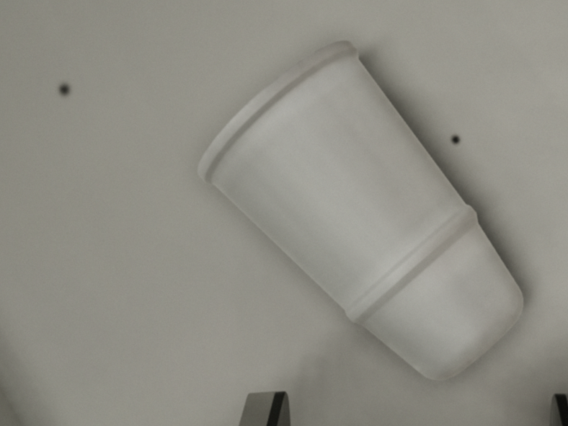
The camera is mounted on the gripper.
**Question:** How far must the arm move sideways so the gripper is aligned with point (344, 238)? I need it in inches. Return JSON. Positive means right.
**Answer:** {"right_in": -0.6}

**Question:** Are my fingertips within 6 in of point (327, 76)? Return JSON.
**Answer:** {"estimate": true}

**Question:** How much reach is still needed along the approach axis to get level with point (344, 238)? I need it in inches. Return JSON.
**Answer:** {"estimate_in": 1.6}

